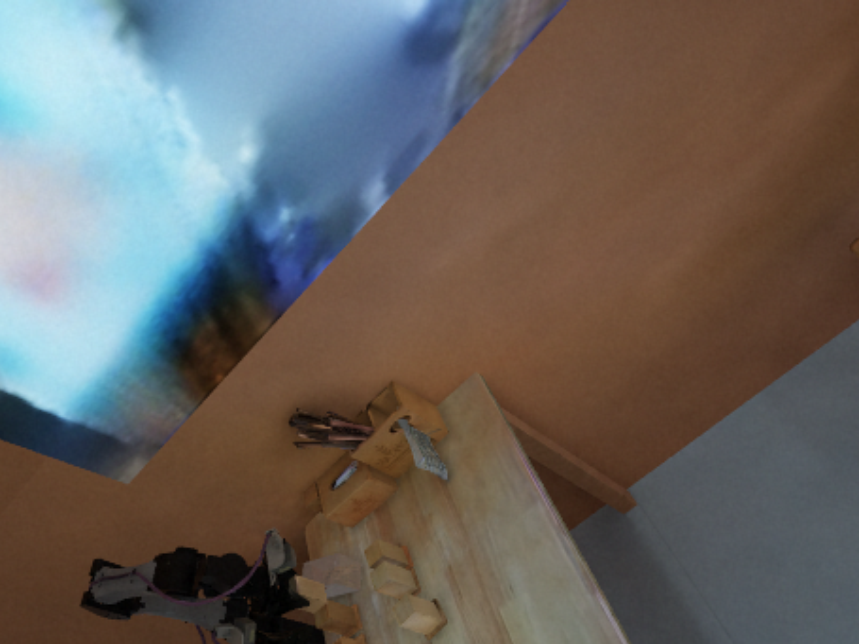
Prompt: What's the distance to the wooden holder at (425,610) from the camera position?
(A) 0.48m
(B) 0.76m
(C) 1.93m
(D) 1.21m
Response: (D) 1.21m

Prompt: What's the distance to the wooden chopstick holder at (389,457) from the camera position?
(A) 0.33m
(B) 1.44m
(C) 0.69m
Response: (B) 1.44m

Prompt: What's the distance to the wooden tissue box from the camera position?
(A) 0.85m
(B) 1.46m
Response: (B) 1.46m

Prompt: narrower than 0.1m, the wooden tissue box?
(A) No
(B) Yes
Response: (A) No

